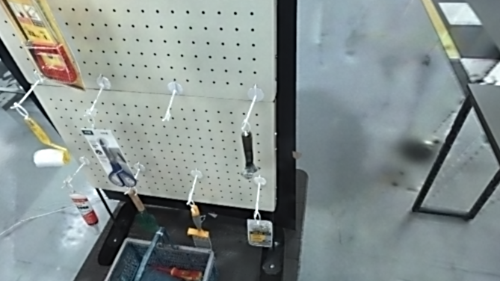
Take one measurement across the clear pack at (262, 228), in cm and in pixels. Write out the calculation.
Real span ≈ 6.4 cm
Edges: (248, 228), (271, 228)
Span in the image = 271 - 248 = 23 px
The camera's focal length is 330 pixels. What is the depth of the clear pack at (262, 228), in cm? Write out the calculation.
Depth = focal length · real span / span in the image = 330 · 6.4 / 23 = 91.8 cm
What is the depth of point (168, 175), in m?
0.941
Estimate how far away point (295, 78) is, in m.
0.674
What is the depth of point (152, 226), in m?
1.027
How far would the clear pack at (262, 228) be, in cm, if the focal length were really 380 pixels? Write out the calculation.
Depth = focal length · real span / span in the image = 380 · 6.4 / 23 = 105.7 cm
